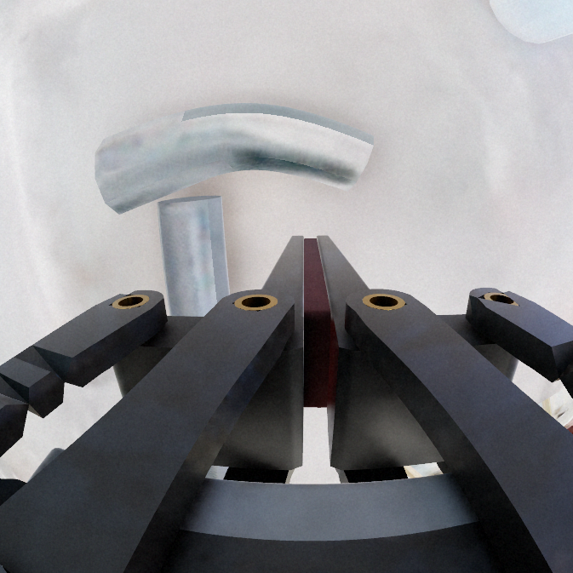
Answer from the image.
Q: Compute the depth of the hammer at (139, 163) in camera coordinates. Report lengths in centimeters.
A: 12.6 cm.
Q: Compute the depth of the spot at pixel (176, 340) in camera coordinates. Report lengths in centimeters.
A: 4.5 cm.
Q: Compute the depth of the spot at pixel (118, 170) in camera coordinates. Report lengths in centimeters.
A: 12.6 cm.
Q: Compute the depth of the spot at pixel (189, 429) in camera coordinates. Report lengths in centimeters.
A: 2.2 cm.
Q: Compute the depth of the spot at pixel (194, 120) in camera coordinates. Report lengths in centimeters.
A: 12.7 cm.
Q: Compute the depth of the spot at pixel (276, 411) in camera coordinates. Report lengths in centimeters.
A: 4.5 cm.
